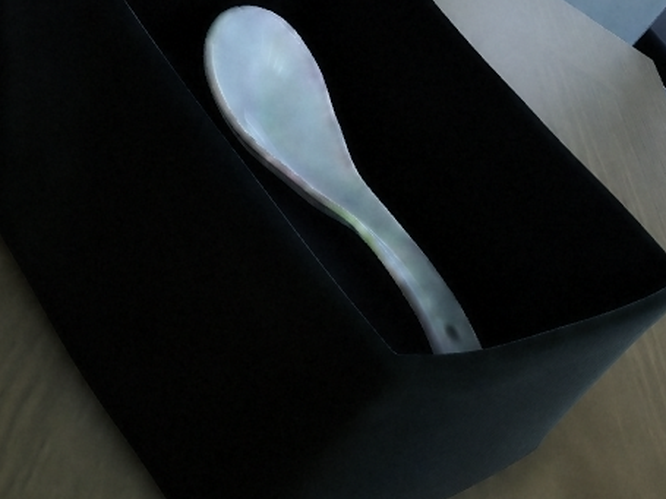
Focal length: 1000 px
Depth estimate for the white spoon near (249, 68), please. Round it. Don't use digits.
Answer:
thirty-one centimetres
Checking: how far is the spot at pixel (350, 439) from the white spoon near (249, 68)? Round it. Don't use digits.
Answer:
sixteen centimetres
Judging by depth only, is the spot at pixel (350, 439) nearer to the viewer than the spot at pixel (325, 62)?
Answer:
yes
Please tell me the depth of the spot at pixel (32, 332) as seen from the camera. Round it. Don't use digits.
Answer:
twenty-two centimetres
So how far away from us is the spot at pixel (444, 411) in this picture? Round it. Don't use digits.
Answer:
nineteen centimetres
what is distance of the spot at pixel (486, 245) to the camera
Round it. Don't use digits.
Answer:
thirty-one centimetres
Tell me how far it is between the spot at pixel (486, 245) and the spot at pixel (32, 332). Round it. Don't use digits.
Answer:
fourteen centimetres
the depth at the spot at pixel (590, 2)? Round it. Don't use digits.
Answer:
seventy-seven centimetres
